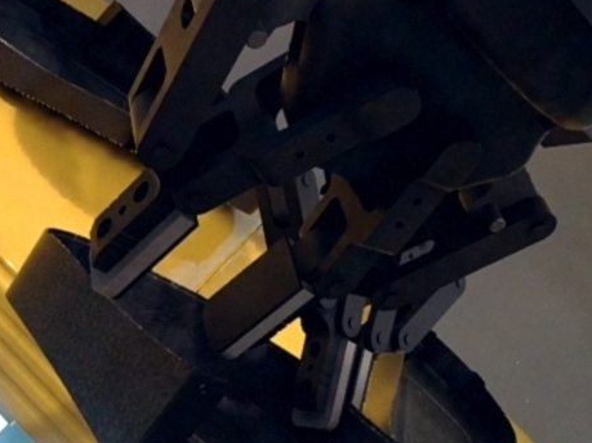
Of the black plastic housing near (49, 59) and the surface at (65, 220), which sits deeper in the scene? Answer in JSON.

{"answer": "black plastic housing near (49, 59)"}

Next: the surface at (223, 352) or the surface at (422, 50), which is closer to the camera? Answer in JSON.

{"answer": "surface at (422, 50)"}

camera to the surface at (323, 273) distance pls
Give it in cm. Answer in JSON.

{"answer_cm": 29.5}

Which is the more distant of the surface at (351, 72) and the surface at (289, 426)? Answer in JSON.

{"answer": "surface at (289, 426)"}

Work out how far the surface at (557, 18) is from the camera's viewpoint. Give it in cm. Answer in JSON.

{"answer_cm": 22.2}

Work out how far the surface at (223, 352) is from the black plastic housing near (49, 59). Give it in cm. Answer in JSON.

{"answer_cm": 45.9}

